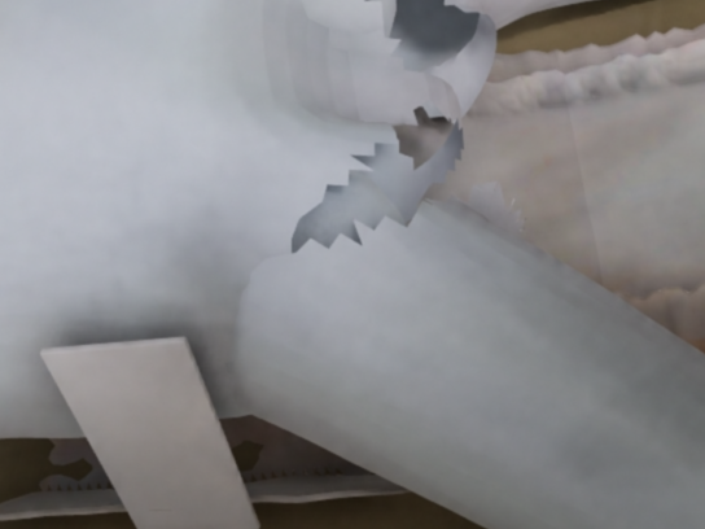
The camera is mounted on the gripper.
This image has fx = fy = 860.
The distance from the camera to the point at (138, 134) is 0.186m.
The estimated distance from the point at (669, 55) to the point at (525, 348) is 0.151m.
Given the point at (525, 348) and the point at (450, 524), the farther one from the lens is the point at (450, 524).
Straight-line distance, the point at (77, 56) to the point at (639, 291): 0.161m.
